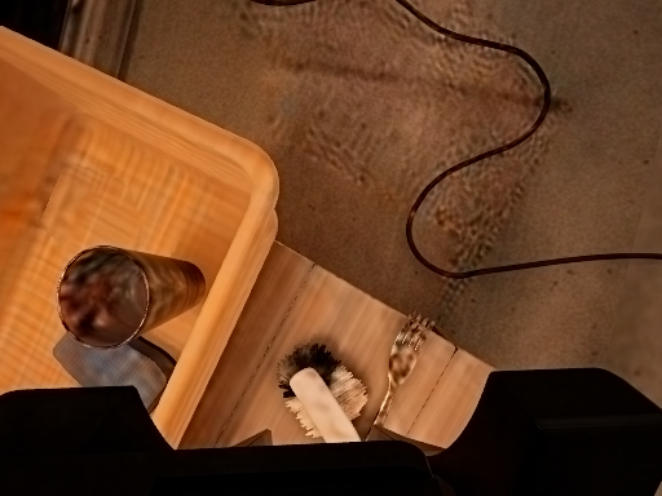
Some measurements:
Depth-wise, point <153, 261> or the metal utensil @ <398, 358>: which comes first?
point <153, 261>
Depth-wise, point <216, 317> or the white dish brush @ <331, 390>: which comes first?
point <216, 317>
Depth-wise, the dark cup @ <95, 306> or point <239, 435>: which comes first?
the dark cup @ <95, 306>
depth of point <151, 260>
0.244m
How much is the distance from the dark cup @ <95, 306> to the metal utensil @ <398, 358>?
0.262m
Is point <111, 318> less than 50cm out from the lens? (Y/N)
Y
